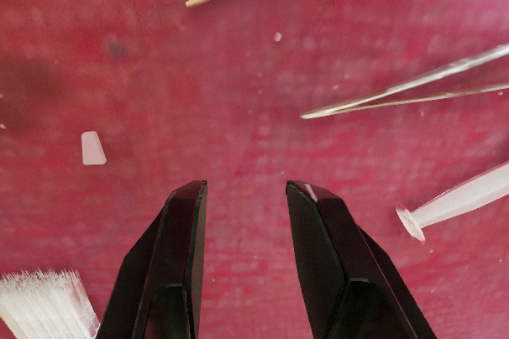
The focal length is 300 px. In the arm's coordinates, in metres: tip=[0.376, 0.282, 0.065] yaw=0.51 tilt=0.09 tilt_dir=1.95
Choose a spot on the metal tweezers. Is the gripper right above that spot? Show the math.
Metal tweezers: pixel (380, 93)
Going straight down, the gripper lands at: (242, 147)
Error right in the picture ≈ 0.058 m
Error up in the picture ≈ 0.030 m
Picture right, in the arm's axes = (cos(yaw), sin(yaw)) = (cos(0.51), sin(0.51)) = (0.873, 0.488)
Picture up, in the arm's axes = (-sin(yaw), cos(yaw)) = (-0.488, 0.873)
Move = error right × picture right + error up × picture up = 0.058 × (0.873, 0.488) + 0.030 × (-0.488, 0.873) = (0.036, 0.054) m
New position = tip + move = (0.376, 0.282) + (0.036, 0.054) = (0.412, 0.336) m
Length of the move = √(0.036² + 0.054²) = 0.065 m
Lined up (within 0.02 m)? 0.065 ≥ 0.02, so no
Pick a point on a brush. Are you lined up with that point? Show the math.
Brush: pixel (27, 306)
Going straight down, the gripper lands at: (242, 147)
Error right in the picture ≈ -0.116 m
Error up in the picture ≈ -0.094 m
Picture right, in the arm's axes = (cos(yaw), sin(yaw)) = (cos(0.51), sin(0.51)) = (0.873, 0.488)
Picture up, in the arm's axes = (-sin(yaw), cos(yaw)) = (-0.488, 0.873)
Move = error right × picture right + error up × picture up = -0.116 × (0.873, 0.488) + (-0.094) × (-0.488, 0.873) = (-0.055, -0.139) m
New position = tip + move = (0.376, 0.282) + (-0.055, -0.139) = (0.321, 0.143) m
Length of the move = √((-0.055)² + (-0.139)²) = 0.149 m
Lined up (within 0.02 m)? 0.149 ≥ 0.02, so no
